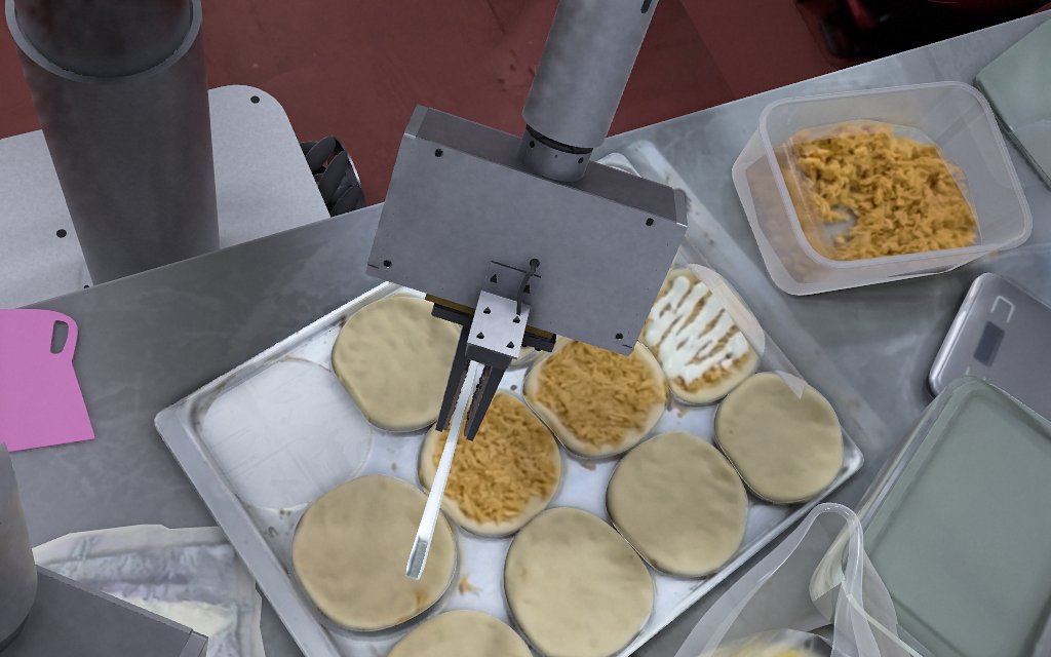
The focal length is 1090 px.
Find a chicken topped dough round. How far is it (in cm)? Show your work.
Pixel: (617, 414)
Edge pixels: (561, 346), (641, 439)
Size in pixels = √((641 - 561)² + (439 - 346)²) = 123 px
True size ≈ 9.0 cm
Distance = focal length · true size / size in pixels = 1090 · 9.0 / 123 = 79.8 cm
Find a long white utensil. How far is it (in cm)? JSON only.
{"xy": [424, 540], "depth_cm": 61.9}
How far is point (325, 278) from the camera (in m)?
0.81
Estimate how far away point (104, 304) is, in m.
0.76
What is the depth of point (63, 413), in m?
0.72
